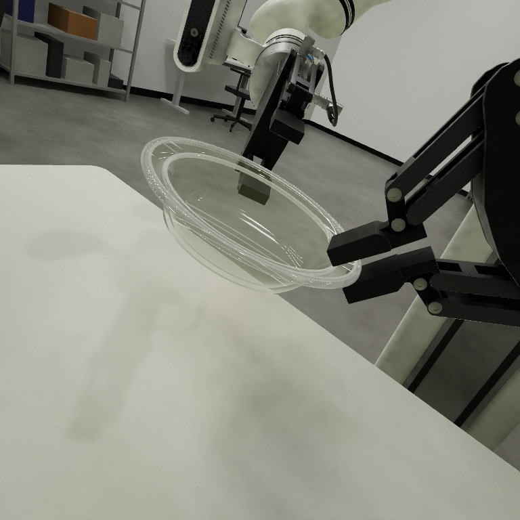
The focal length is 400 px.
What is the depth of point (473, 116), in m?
0.117
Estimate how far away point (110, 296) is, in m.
0.372
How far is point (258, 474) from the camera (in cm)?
26.6
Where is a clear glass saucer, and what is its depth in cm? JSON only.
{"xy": [236, 206], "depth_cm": 18.5}
